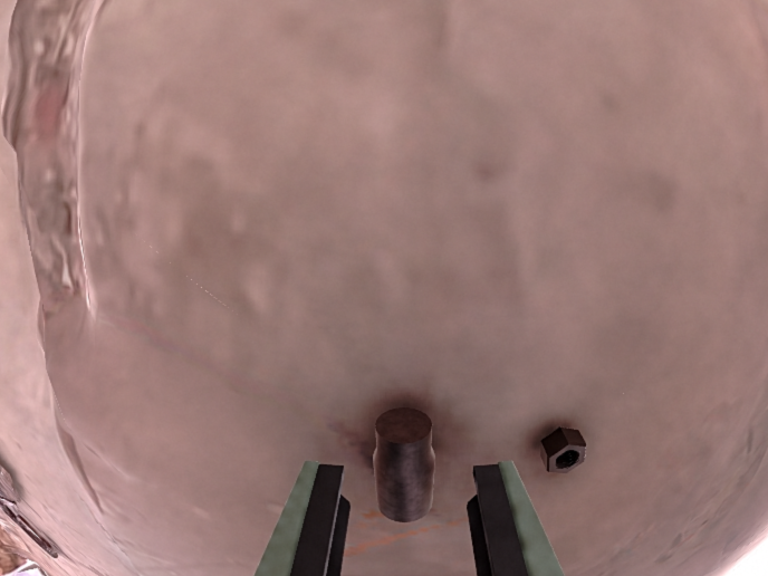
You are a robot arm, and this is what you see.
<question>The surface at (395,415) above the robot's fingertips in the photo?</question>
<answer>Yes.</answer>
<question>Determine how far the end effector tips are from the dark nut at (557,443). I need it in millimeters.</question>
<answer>Estimated at 53 mm.</answer>
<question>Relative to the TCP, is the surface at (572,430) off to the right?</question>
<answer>Yes</answer>
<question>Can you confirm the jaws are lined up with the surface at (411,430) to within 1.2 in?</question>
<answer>Yes</answer>
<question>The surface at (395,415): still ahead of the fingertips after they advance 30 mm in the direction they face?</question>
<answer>No</answer>
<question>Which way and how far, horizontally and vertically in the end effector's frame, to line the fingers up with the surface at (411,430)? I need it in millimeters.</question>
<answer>It's 1 mm right and 20 mm up in the gripper's frame.</answer>
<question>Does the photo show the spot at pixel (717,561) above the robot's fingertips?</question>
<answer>No.</answer>
